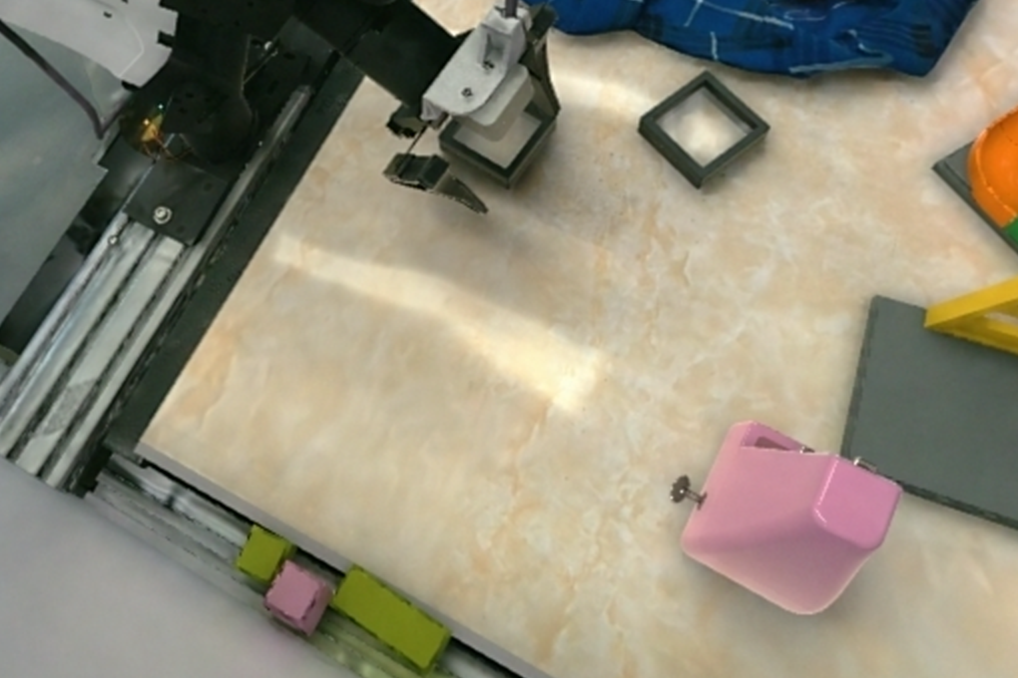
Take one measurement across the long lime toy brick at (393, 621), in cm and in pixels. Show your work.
Physical size ≈ 7.9 cm
Opposite edges: (340, 584), (440, 654)
Size in pixels = √((440 − 340)² + (654 − 584)²) = 122 px
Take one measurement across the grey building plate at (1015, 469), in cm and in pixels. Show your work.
Physical size ≈ 11.4 cm
Opposite edges: (936, 504), (989, 347)
Size in pixels = √((989 − 936)² + (504 − 347)²) = 166 px
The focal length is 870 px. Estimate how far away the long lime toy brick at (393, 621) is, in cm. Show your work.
Distance from the camera = focal length × physical size ÷ size in pixels = 870 × 7.9 ÷ 122 = 56.3 cm
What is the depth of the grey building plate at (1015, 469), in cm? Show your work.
Distance from the camera = focal length × physical size ÷ size in pixels = 870 × 11.4 ÷ 166 = 59.7 cm
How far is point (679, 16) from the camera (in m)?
0.722
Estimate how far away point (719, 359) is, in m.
0.624
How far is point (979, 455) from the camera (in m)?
0.561
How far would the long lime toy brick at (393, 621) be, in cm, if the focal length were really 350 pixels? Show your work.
Distance from the camera = focal length × physical size ÷ size in pixels = 350 × 7.9 ÷ 122 = 22.7 cm
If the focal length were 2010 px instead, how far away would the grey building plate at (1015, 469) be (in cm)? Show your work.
Distance from the camera = focal length × physical size ÷ size in pixels = 2010 × 11.4 ÷ 166 = 138.0 cm
